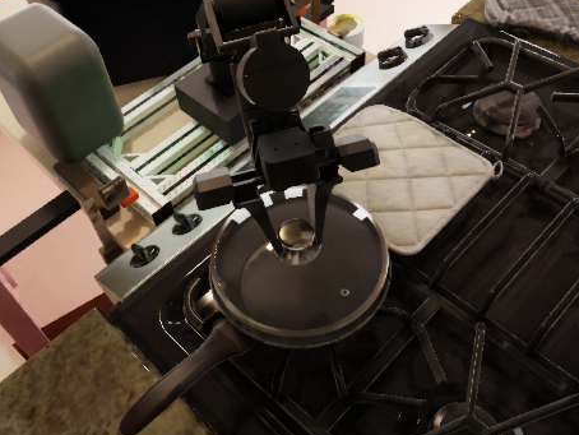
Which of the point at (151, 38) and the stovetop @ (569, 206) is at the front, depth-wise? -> stovetop @ (569, 206)
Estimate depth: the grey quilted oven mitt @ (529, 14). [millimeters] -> 1053
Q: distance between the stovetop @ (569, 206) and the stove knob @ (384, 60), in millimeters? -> 425
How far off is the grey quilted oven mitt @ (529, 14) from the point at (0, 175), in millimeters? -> 1866
